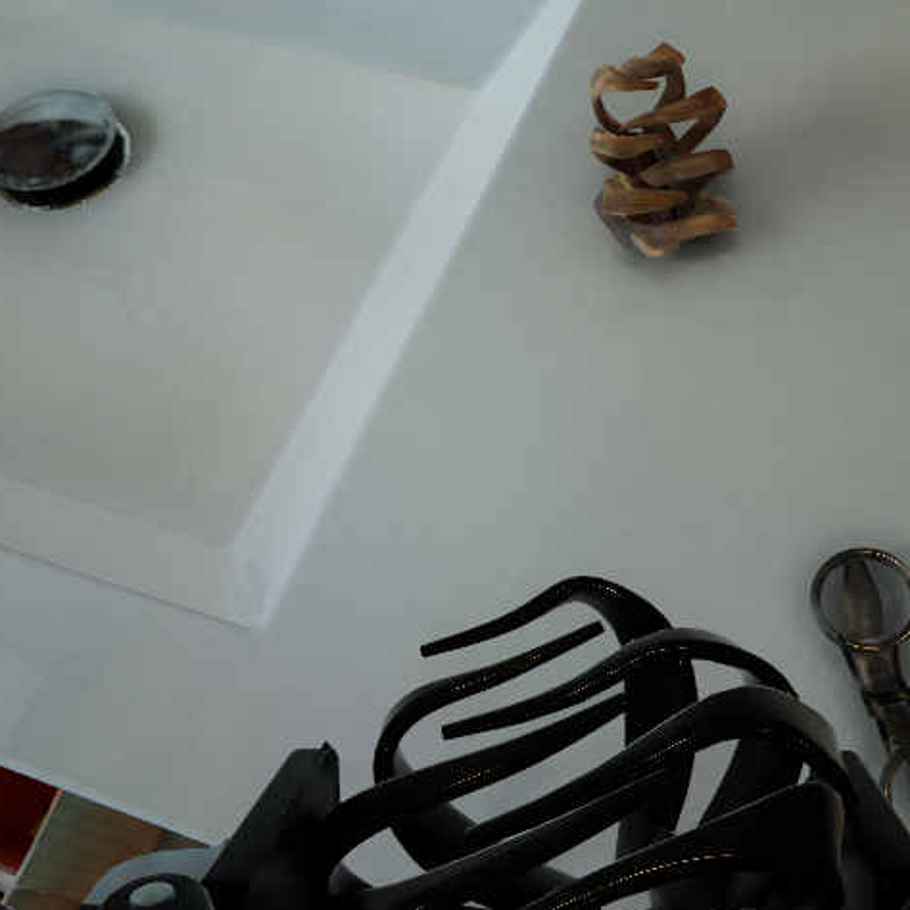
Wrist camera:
In which direction and by how much should the end effector translate sideways to align with pixel 467,171?
A: left by 4.8 cm
B: right by 4.8 cm
A
Which is the closer one to the gripper tips, the brown hair clip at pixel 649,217 or pixel 269,160?
A: pixel 269,160
B: the brown hair clip
B
Move the jaws to point at pixel 171,811: how far each way?
A: right by 9.7 cm, up by 4.0 cm
B: right by 9.7 cm, down by 4.0 cm
C: left by 9.7 cm, down by 4.0 cm
D: left by 9.7 cm, up by 4.0 cm
C
Pixel 171,811 — how far ahead of the fingertips along the approach axis?
A: 3.9 cm
B: 7.5 cm
C: 2.0 cm
B
